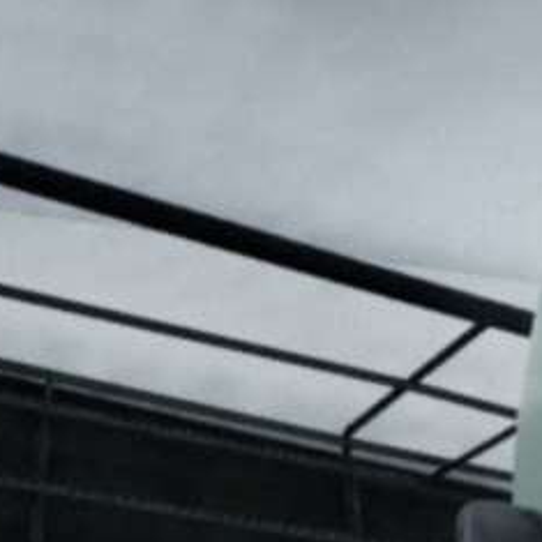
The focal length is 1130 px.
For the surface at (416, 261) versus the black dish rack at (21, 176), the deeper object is the surface at (416, 261).
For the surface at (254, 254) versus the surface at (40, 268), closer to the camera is the surface at (254, 254).
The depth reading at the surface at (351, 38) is 40.0 cm.
